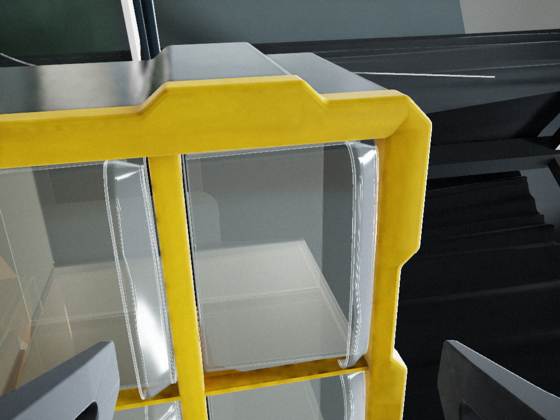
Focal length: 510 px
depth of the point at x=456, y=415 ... 11.5 centimetres
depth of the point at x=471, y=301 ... 159.4 centimetres
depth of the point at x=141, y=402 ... 23.7 centimetres
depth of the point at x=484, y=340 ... 155.0 centimetres
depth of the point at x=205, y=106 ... 18.1 centimetres
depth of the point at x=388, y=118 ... 19.7 centimetres
